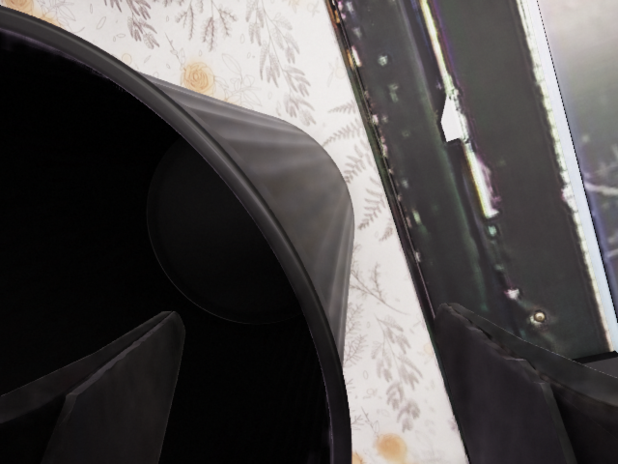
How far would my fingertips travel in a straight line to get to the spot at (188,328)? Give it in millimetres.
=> 281 mm
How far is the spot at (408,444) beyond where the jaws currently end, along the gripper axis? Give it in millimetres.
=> 65 mm
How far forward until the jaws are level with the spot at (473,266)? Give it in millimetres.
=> 152 mm
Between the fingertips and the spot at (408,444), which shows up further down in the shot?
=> The spot at (408,444)
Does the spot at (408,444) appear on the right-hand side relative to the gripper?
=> Yes
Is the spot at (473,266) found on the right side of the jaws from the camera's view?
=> Yes
